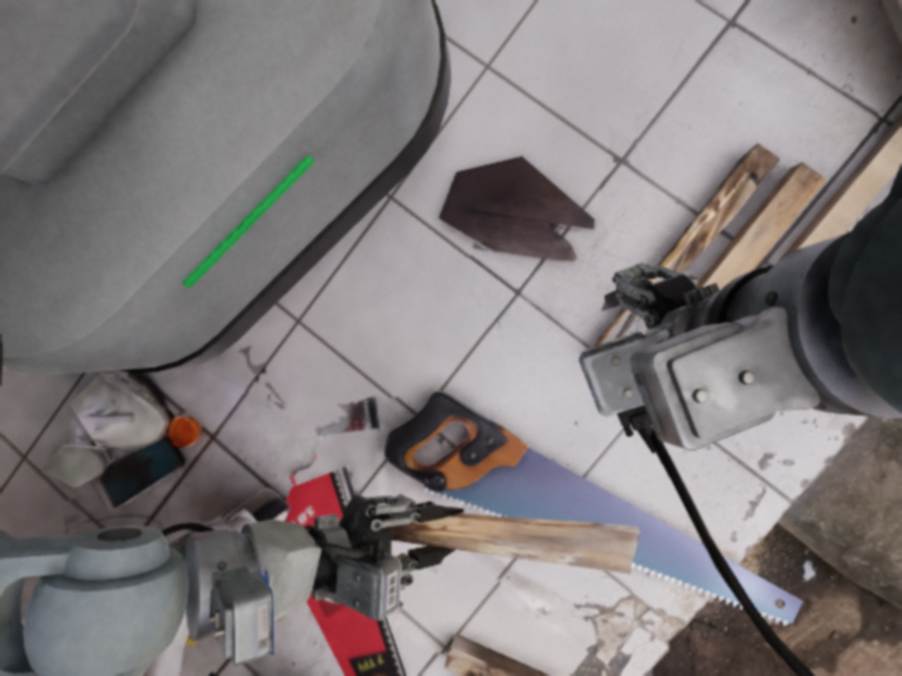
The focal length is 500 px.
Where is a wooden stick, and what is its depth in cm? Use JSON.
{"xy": [791, 185], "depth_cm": 54.9}
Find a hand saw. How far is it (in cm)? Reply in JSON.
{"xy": [470, 466], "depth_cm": 60.6}
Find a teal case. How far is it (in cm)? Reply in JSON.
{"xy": [126, 472], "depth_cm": 66.7}
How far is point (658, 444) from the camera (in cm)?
29.5
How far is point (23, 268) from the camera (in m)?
0.415
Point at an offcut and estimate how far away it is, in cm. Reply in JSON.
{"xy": [601, 538], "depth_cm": 46.8}
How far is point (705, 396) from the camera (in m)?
0.191
